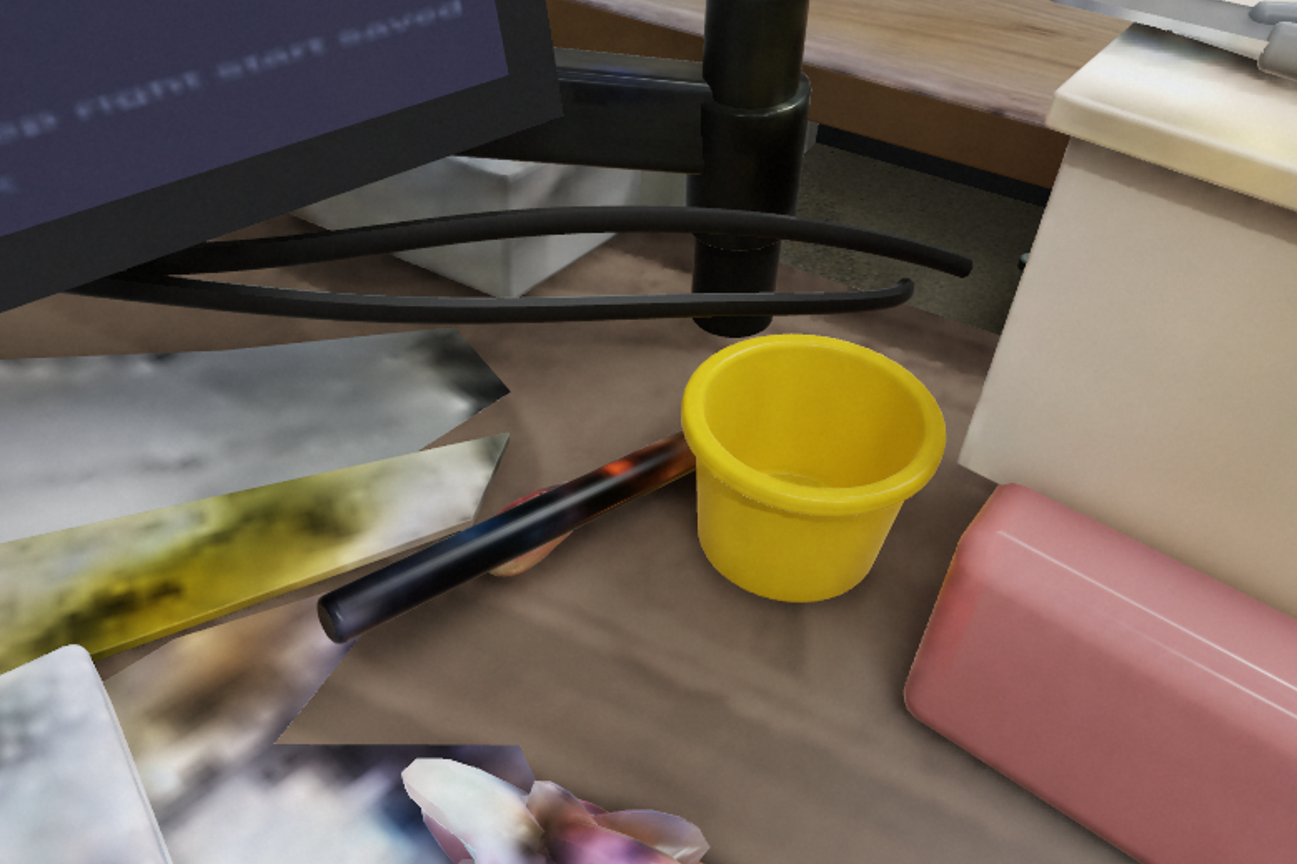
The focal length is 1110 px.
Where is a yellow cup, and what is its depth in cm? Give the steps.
Position in the image: (823, 418)
Opposite edges: (716, 568), (864, 348)
Span in the image = sqrt((864 - 716)^2 + (568 - 348)^2) = 265 px
Actual span ≈ 8.7 cm
Depth = focal length * actual span / span in the image = 1110 * 8.7 / 265 = 36.4 cm
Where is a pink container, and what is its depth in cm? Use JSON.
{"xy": [1156, 695], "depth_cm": 26.1}
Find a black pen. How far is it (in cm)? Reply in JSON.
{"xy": [358, 606], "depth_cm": 31.0}
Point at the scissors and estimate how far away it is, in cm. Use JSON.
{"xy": [1294, 45], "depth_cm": 22.6}
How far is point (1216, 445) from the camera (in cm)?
25.1
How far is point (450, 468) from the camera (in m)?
0.40
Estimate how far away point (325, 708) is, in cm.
32.7
